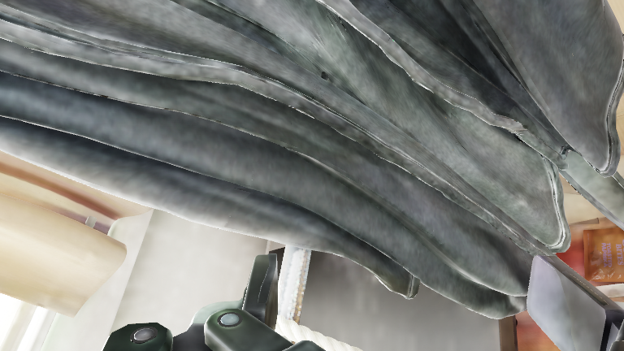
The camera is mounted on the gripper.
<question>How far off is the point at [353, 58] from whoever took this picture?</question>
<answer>38.4 centimetres.</answer>
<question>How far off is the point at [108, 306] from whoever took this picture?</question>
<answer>111.2 centimetres.</answer>
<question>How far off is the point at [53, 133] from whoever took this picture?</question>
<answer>29.3 centimetres.</answer>
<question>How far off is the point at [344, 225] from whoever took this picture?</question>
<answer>39.0 centimetres.</answer>
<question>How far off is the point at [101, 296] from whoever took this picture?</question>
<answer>110.7 centimetres.</answer>
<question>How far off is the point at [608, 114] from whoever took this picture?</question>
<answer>45.6 centimetres.</answer>
